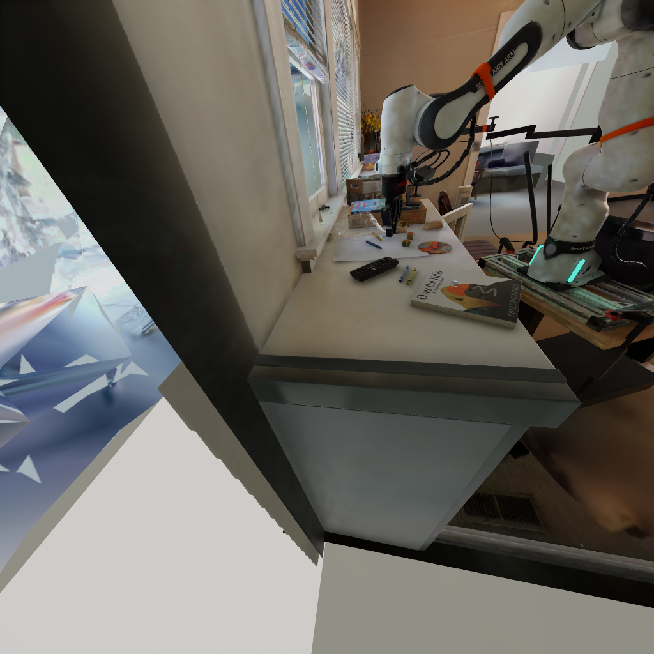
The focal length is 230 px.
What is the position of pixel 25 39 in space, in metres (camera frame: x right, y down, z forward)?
(-0.180, -0.172, 0.139)

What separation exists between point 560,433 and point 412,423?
4.866ft

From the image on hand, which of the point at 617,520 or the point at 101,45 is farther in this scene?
the point at 617,520

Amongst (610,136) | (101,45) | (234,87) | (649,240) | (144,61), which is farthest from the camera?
(649,240)

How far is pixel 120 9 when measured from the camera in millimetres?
190

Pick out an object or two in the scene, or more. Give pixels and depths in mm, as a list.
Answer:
- black remote [372, 268]: 612 mm
- book [454, 301]: 463 mm
- clear plastic bag [361, 221]: 823 mm

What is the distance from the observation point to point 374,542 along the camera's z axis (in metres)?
1.009

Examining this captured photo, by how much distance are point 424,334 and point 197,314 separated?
14.28 inches

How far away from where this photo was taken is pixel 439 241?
2.464 ft

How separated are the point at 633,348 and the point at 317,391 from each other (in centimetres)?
208.7

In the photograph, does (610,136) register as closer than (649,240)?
Yes

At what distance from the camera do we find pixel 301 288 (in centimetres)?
61.0

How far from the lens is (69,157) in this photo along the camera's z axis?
159mm

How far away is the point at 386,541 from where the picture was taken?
976 millimetres

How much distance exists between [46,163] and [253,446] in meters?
0.414

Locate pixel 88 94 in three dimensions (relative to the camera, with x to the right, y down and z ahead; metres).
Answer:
(-0.174, -0.170, 0.170)

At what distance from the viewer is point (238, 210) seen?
357mm

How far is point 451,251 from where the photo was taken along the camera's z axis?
68.1cm
